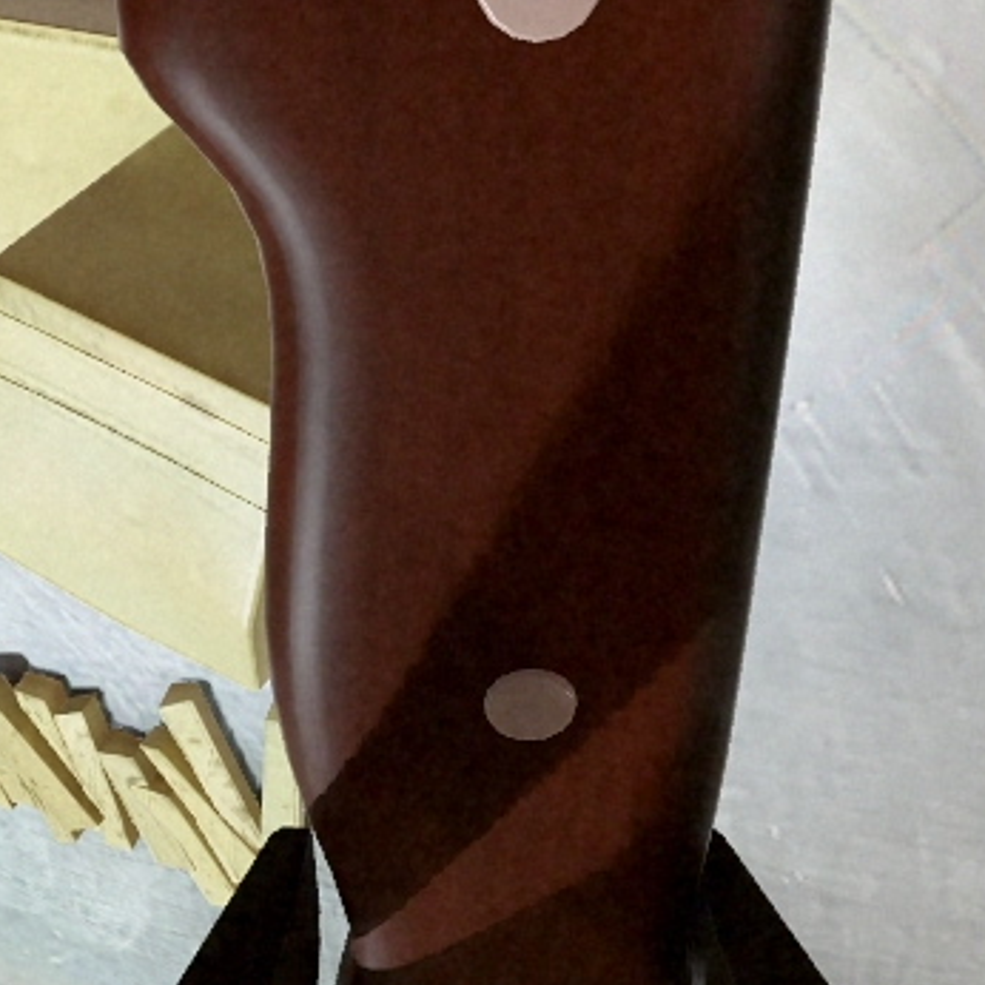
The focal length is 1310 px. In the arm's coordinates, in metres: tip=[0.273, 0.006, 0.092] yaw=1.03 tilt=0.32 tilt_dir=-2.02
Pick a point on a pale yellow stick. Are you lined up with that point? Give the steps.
Pale yellow stick: at (118, 750)
Where the gripper would land: (764, 146)
Offset right in the image ≈ -0.173 m
Offset up in the image ≈ -0.221 m
Image right, in the arm's axes = (cos(yaw), sin(yaw)) = (cos(1.03), sin(1.03)) = (0.515, 0.857)
Image up, in the arm's axes = (-sin(yaw), cos(yaw)) = (-0.857, 0.515)
Move = offset right × image right + offset up × image up = -0.173 × (0.515, 0.857) + (-0.221) × (-0.857, 0.515) = (0.100, -0.262) m
Goal = tip + move = (0.273, 0.006) + (0.100, -0.262) = (0.373, -0.256) m
Distance to move = √(0.100² + (-0.262)²) = 0.280 m
Lined up (within 0.02 m)? 0.280 ≥ 0.02, so no
